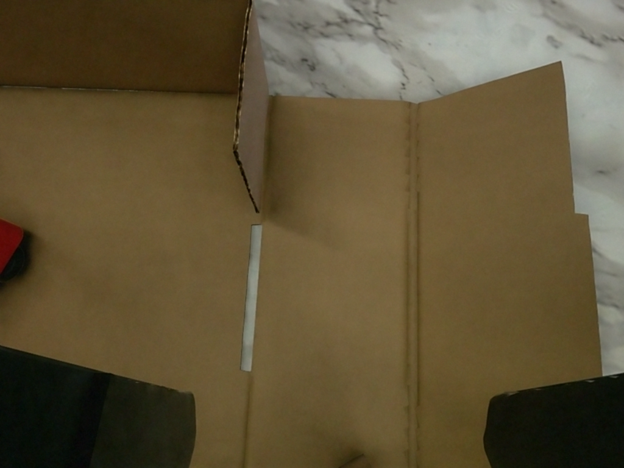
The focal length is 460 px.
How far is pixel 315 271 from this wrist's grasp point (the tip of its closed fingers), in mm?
99

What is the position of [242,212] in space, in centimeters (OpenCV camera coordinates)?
(-3.0, -0.9, 19.7)

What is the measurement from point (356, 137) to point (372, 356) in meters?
0.093

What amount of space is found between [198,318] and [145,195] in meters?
0.059

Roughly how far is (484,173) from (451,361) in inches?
2.86

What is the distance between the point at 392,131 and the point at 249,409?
0.429ft

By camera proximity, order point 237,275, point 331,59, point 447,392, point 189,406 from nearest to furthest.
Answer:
point 189,406 → point 447,392 → point 237,275 → point 331,59

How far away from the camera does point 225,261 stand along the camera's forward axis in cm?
19.2

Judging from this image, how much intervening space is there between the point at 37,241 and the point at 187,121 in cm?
8.2

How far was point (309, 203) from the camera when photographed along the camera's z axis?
197mm

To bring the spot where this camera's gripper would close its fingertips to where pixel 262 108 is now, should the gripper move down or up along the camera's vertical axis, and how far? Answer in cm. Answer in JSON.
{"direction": "up", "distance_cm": 8.0}

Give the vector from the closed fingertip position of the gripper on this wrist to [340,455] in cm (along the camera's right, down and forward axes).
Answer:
(0.4, 5.4, 8.2)

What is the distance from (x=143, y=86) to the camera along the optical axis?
0.677ft

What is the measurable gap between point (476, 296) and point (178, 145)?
0.457 feet

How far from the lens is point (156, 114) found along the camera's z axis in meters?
0.208

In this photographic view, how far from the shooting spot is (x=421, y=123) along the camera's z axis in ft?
0.660

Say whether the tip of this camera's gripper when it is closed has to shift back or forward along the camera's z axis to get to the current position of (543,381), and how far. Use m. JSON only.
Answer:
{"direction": "forward", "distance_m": 0.060}

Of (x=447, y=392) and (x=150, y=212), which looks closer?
(x=447, y=392)

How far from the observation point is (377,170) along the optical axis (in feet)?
0.654

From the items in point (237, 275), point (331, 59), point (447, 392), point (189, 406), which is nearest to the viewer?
point (189, 406)

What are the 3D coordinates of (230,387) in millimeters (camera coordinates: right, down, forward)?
(-32, 60, 180)

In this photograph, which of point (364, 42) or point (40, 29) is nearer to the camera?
point (40, 29)

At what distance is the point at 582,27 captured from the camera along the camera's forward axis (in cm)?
21.5

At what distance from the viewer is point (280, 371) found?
181mm

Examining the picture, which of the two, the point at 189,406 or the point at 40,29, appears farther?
the point at 40,29

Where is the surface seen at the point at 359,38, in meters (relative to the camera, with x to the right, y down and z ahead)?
(0.022, -0.092, 0.216)

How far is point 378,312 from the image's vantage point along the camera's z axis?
0.186 meters
